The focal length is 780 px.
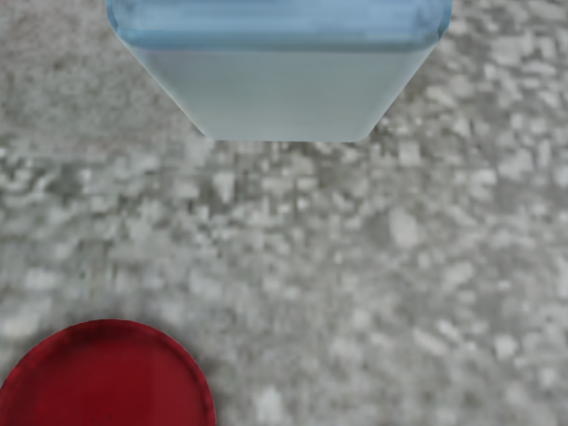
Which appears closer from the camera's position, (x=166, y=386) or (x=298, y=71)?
(x=298, y=71)

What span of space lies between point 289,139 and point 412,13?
0.084 metres

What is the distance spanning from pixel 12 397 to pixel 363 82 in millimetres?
247

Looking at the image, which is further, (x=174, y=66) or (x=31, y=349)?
(x=31, y=349)

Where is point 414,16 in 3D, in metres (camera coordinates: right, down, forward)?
(0.014, -0.021, 0.082)

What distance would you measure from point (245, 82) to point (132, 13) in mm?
24

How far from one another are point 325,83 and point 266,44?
0.020 meters

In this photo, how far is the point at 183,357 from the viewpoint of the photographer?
308 mm

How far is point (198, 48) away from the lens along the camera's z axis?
0.085 metres

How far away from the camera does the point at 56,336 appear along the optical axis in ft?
1.015

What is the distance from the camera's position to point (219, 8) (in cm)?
8.2

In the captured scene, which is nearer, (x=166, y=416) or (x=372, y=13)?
(x=372, y=13)

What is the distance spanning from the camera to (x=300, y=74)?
97 millimetres

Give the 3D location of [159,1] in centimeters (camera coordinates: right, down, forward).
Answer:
(-1.3, -2.2, 8.2)

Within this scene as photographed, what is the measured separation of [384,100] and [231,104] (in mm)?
24

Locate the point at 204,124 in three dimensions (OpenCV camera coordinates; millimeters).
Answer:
(-15, -16, 145)

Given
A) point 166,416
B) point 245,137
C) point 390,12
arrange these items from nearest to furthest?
point 390,12 → point 245,137 → point 166,416

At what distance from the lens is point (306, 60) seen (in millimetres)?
89

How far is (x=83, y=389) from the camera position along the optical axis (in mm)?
303

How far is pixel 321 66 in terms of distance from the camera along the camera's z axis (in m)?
0.092

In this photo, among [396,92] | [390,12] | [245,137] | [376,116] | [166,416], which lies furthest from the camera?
[166,416]

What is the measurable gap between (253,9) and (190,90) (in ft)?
0.098

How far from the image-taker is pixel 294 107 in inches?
4.81
